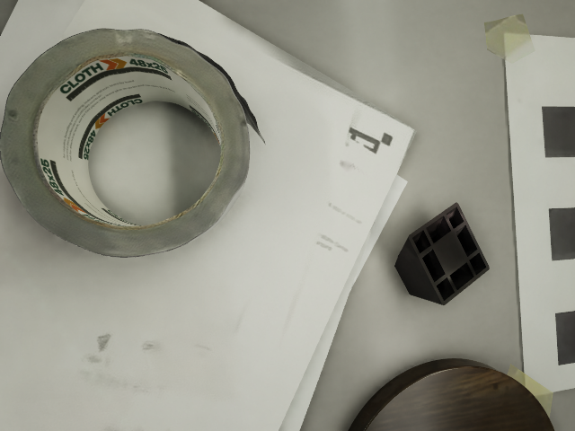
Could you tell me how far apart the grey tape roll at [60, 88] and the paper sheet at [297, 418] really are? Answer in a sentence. As the crow flies, the grey tape roll at [60, 88] to the paper sheet at [297, 418] is 22.1 cm.
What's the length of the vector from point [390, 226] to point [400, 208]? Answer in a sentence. The Euclidean distance from point [390, 226] to point [400, 208] measures 1.5 cm.
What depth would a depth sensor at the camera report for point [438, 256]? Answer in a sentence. The distance between the lens and point [438, 256] is 19.4 cm.
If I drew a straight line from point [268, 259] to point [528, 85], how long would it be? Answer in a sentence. The 3D distance between point [268, 259] and point [528, 85] comes to 24.2 cm.
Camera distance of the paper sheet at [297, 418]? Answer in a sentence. From the lens, the paper sheet at [297, 418] is about 19.6 cm away.
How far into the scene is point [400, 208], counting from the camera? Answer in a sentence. Point [400, 208] has a depth from the camera of 21.8 cm.
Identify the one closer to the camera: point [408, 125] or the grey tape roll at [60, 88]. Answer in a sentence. In this photo, of point [408, 125] and the grey tape roll at [60, 88], the one closer to the camera is the grey tape roll at [60, 88].
